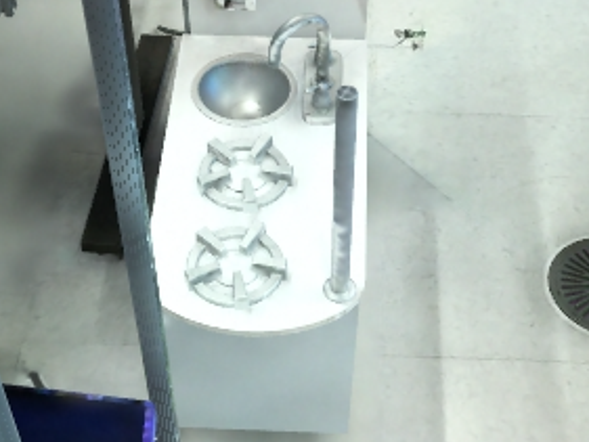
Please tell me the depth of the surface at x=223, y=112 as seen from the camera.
1.87m
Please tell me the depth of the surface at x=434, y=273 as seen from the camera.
2.16m
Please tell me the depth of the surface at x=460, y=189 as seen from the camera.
2.30m
